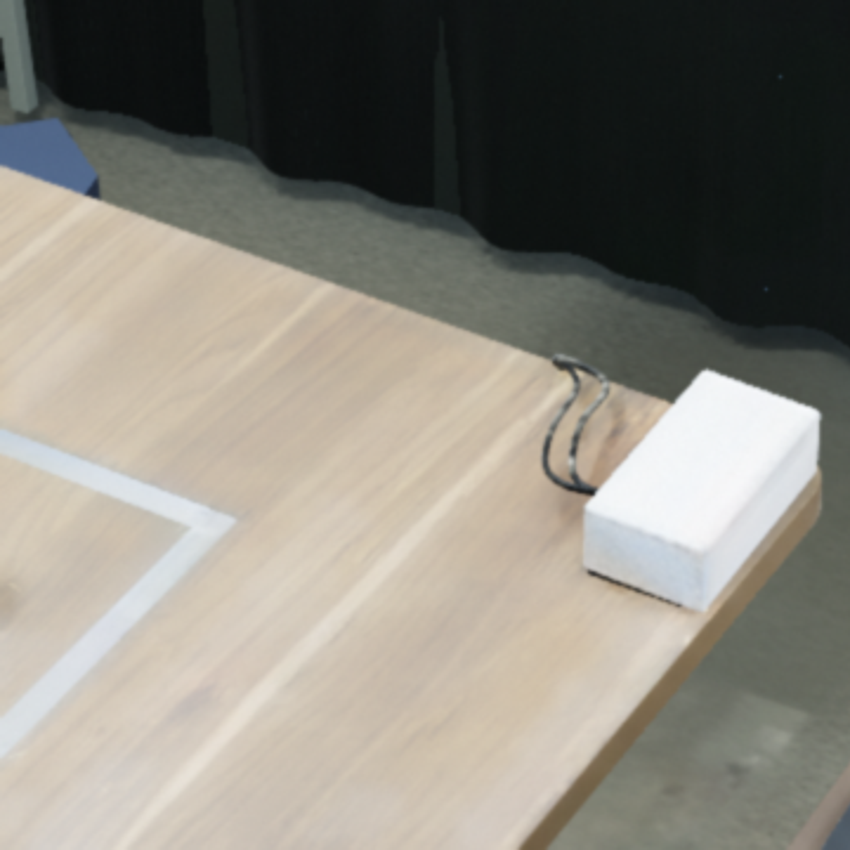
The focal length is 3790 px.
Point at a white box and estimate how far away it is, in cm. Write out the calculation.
Location: (671, 515)
Opposite edges: (543, 471), (792, 502)
Size in pixels = √((792 − 543)² + (502 − 471)²) = 251 px
True size ≈ 13.8 cm
Distance = focal length × true size / size in pixels = 3790 × 13.8 / 251 = 208.4 cm
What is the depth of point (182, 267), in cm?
225.6
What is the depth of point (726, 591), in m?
2.034
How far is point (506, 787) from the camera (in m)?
1.910
